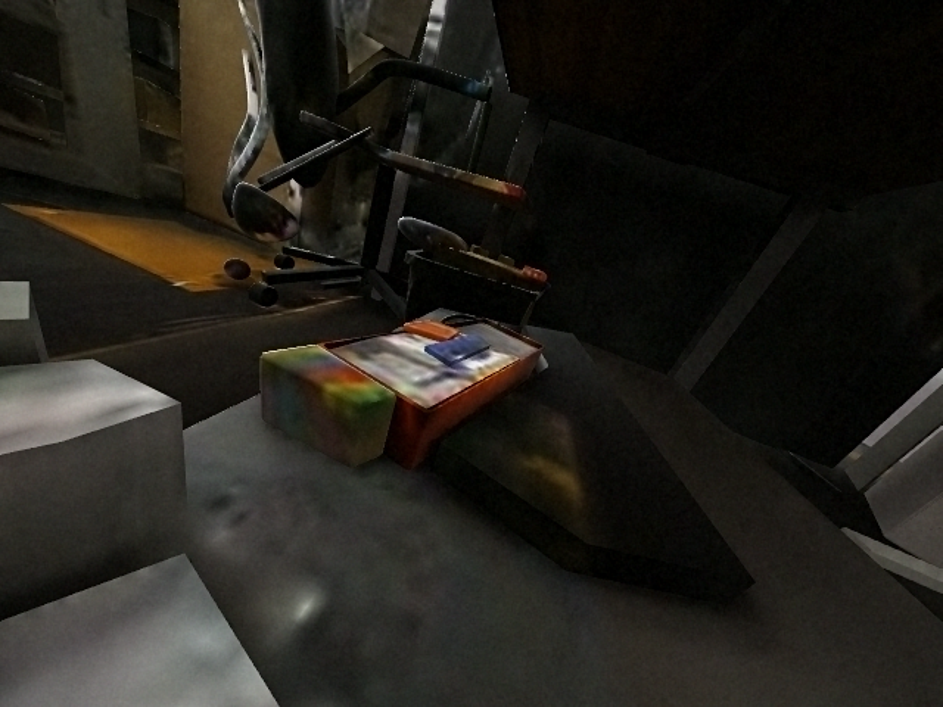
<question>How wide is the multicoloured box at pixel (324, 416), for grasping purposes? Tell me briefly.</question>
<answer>That'd be about 67 mm.</answer>
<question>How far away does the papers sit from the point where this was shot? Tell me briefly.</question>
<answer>Somewhere near 250 mm.</answer>
